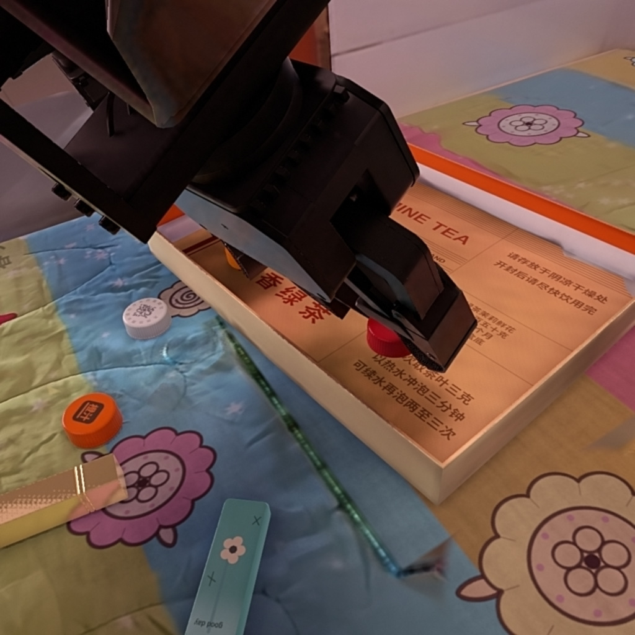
Need the farther of the white bottle cap at <154, 324> and the orange bottle cap at <97, 424> from the camera. Comparing the orange bottle cap at <97, 424> and the white bottle cap at <154, 324>, the more distant object is the white bottle cap.
How long would a straight line from the white bottle cap at <154, 324> to the orange bottle cap at <97, 424> be, in millimetres? From the white bottle cap at <154, 324> to the orange bottle cap at <97, 424> it is 84 millimetres.
The surface at <358, 342> to the surface at <80, 472>, how far, in millimetres? Taking depth into account, the surface at <358, 342> and the surface at <80, 472> are 175 millimetres apart.
From the camera's point of view, is the surface at <358, 342> or the long beige box at <103, 474> farther away? Between the long beige box at <103, 474> and the surface at <358, 342>, the more distant from the lens is the surface at <358, 342>.
what depth is the surface at <346, 205> at
(in millimetres) The distance from the camera to the surface at <346, 205> is 189 millimetres.
Could you figure out which of the turquoise rectangular box at <237, 537> and the surface at <229, 145> is farther away? In terms of distance to the camera, between the turquoise rectangular box at <237, 537> and the surface at <229, 145> the larger belongs to the turquoise rectangular box at <237, 537>.
depth of the surface at <484, 278>
(in millimetres) The surface at <484, 278> is at a depth of 400 millimetres.
